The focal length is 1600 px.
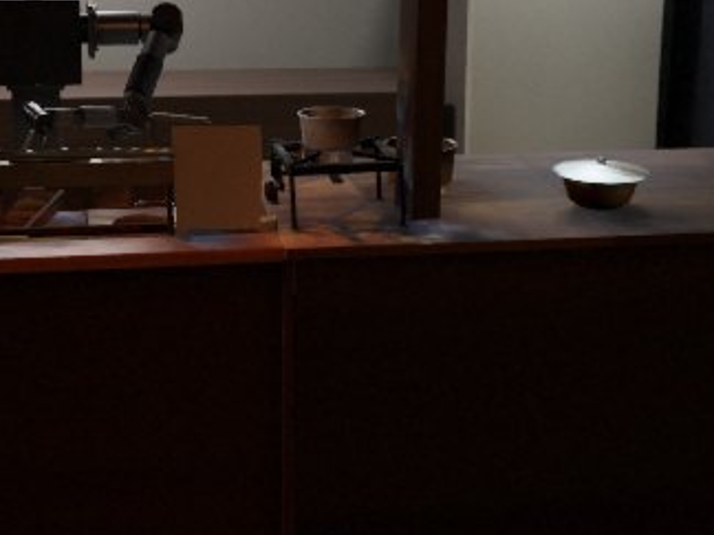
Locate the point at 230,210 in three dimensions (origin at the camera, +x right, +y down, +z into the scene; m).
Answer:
(-0.322, -0.146, 4.086)

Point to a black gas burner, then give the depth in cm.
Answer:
[344, 164], 410.6 cm

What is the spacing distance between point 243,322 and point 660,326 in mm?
1116

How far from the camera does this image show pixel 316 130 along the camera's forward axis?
417.6cm

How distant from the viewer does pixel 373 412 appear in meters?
4.18

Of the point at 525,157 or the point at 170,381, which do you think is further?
the point at 525,157

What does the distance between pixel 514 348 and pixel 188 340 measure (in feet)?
2.79

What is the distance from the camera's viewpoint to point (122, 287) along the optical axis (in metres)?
4.00

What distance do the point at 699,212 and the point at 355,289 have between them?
1.03 meters

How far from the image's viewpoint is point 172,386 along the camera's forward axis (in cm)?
410.4

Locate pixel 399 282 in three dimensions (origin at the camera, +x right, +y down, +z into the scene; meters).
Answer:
(0.110, 0.039, 4.088)

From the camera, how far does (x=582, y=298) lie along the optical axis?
420.2 cm

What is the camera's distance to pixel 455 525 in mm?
4326

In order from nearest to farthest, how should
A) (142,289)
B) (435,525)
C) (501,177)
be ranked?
(142,289)
(435,525)
(501,177)

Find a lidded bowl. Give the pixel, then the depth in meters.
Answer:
(600,186), 4.331 meters

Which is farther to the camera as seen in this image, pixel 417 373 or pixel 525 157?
pixel 525 157

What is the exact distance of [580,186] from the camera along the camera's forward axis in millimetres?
4356

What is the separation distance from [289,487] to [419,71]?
3.726ft

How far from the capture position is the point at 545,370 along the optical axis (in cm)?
424.3
